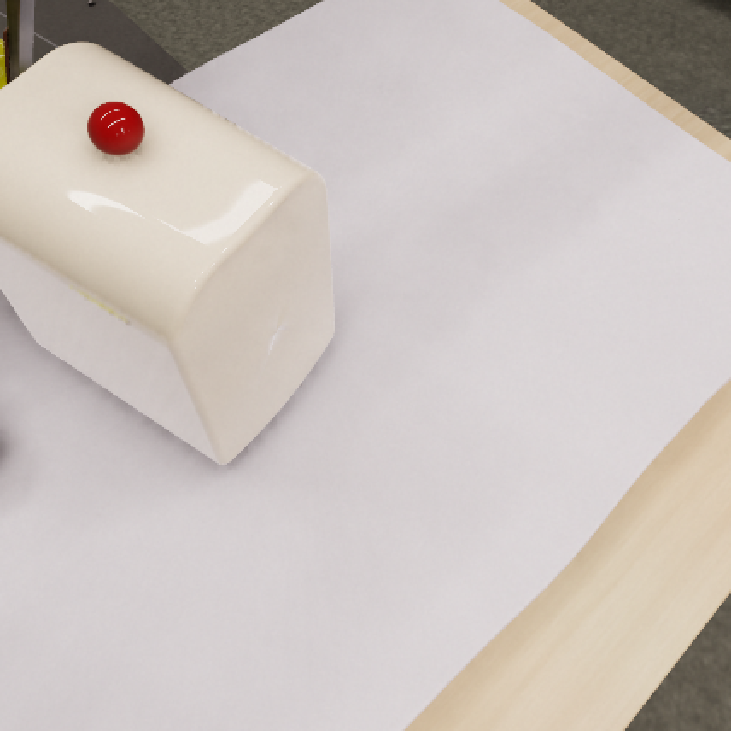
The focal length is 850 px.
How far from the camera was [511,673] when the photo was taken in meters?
0.531

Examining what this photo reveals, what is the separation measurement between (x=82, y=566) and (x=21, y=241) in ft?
0.701

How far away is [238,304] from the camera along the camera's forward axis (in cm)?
43.1

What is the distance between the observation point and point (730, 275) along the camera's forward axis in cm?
63.2

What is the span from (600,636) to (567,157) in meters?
0.373

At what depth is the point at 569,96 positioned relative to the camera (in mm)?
719

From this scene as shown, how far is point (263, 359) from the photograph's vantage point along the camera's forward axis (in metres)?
0.496

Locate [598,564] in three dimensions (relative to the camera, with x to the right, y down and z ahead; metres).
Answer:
(0.152, 0.128, 0.558)

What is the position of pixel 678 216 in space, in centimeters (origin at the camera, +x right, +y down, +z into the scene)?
(25.4, -12.1, 65.8)

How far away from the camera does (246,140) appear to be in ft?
1.416

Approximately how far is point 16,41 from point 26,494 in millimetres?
275

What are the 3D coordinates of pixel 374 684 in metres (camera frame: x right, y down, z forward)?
(0.007, 0.180, 0.512)

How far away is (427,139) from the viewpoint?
69.7 cm

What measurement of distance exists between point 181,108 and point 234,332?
11.9cm

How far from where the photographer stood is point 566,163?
0.684 metres

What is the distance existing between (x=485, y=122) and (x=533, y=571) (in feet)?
1.232

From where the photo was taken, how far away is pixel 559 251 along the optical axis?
25.35 inches

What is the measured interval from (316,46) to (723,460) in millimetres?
489
